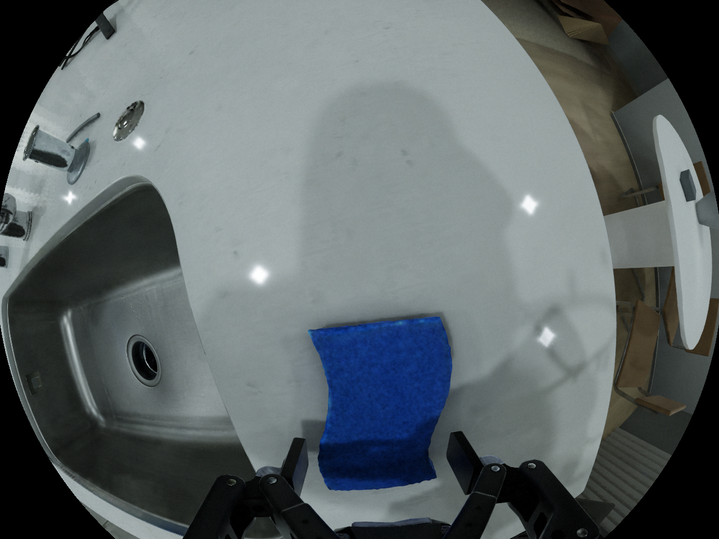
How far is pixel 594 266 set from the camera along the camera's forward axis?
0.485 ft

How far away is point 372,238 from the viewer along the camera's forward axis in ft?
0.47

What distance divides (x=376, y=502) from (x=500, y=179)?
26.0 centimetres

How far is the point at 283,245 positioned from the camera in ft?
0.46

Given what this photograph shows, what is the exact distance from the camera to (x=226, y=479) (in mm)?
70

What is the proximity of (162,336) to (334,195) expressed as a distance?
1.532 ft

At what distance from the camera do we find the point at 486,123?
0.15 metres

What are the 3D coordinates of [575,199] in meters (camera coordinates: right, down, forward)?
(0.180, -0.058, 0.149)

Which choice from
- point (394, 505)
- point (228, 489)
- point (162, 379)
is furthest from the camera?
point (162, 379)

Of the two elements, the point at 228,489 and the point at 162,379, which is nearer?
the point at 228,489

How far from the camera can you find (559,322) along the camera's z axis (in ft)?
0.48

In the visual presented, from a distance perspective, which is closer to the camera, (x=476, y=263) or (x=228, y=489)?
(x=228, y=489)

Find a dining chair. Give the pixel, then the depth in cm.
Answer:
(631, 351), 64.5 cm

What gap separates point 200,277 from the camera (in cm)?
13.8

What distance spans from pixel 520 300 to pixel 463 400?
0.253ft

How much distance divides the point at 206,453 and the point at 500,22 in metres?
0.80

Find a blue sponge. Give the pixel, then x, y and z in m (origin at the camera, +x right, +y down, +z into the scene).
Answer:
(366, 366), at (0.003, 0.047, 0.116)

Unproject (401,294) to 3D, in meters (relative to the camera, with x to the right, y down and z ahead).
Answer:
(0.024, 0.014, 0.142)

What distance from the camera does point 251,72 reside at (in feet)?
0.47
